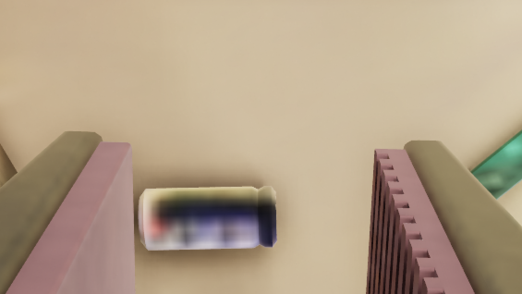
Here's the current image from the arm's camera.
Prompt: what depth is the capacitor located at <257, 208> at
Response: about 5.7 inches

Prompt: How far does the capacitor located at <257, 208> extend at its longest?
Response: about 0.7 inches

